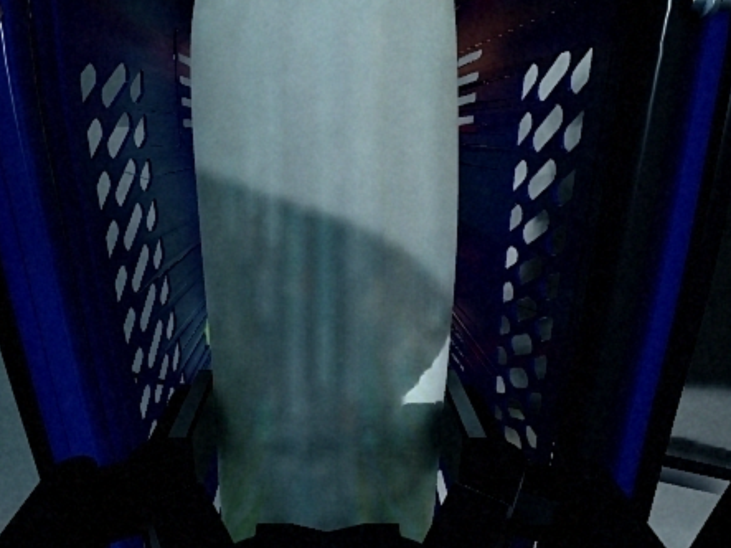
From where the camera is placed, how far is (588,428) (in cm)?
26.2

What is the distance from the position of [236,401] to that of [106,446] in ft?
0.586

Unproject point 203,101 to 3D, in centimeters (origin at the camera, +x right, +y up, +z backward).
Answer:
(-3.8, 4.0, -10.3)

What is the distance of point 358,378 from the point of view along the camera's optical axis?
4.81 inches

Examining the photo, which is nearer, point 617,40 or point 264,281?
point 264,281

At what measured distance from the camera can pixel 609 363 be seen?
0.247m

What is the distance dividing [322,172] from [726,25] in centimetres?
18.6

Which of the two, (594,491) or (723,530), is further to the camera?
(723,530)

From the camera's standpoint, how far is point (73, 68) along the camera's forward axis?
210mm

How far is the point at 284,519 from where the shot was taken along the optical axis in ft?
0.451

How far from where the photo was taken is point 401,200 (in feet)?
0.350

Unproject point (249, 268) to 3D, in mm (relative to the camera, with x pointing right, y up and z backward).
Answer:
(-29, 2, -111)

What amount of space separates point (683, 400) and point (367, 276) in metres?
0.752

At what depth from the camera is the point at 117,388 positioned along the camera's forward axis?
26.6 cm

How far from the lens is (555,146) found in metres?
0.268

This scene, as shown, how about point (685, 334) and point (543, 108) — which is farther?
point (543, 108)

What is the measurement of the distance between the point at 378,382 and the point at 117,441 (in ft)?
0.718

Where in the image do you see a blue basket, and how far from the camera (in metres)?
(631,327), 0.244 metres
